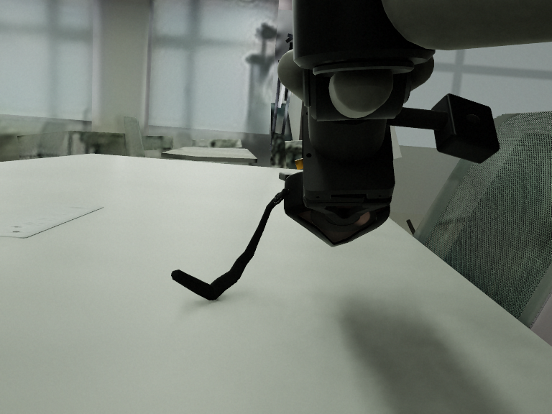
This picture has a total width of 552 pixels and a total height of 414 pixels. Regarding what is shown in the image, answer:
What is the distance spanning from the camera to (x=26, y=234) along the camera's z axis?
2.274ft

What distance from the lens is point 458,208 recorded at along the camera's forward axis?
2.808ft

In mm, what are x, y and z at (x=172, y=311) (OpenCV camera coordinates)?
(-91, 92, 451)

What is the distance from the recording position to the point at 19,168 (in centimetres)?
155.6

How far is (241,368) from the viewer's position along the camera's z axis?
13.88 inches

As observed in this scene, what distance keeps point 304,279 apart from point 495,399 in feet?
0.910

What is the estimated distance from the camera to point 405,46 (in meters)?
0.207

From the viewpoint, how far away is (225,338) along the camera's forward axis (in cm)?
40.2

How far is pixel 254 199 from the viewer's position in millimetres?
1256

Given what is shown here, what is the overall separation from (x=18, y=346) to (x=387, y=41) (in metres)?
0.318

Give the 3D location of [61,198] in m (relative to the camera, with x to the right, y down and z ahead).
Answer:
(-0.437, -0.018, 1.044)

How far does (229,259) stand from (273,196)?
0.706 m

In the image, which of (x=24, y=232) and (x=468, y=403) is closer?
(x=468, y=403)

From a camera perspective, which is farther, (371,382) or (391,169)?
(391,169)

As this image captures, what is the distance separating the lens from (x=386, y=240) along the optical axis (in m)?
0.858

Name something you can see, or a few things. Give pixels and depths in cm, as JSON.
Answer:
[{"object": "black rounded gadget", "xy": [294, 195], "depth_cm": 45.7}]

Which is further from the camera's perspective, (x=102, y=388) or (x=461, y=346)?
(x=461, y=346)

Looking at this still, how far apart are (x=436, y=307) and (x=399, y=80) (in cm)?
32.2
